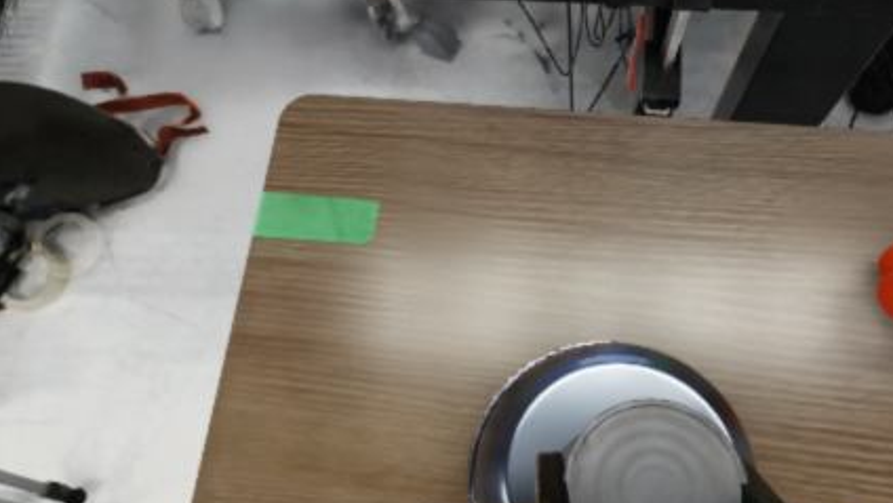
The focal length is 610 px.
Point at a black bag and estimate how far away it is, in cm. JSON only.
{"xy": [17, 161], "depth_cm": 104.8}
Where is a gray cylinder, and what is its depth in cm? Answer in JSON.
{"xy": [630, 489], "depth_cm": 14.2}
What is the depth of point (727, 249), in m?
0.283
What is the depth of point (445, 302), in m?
0.285
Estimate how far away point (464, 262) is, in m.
0.289
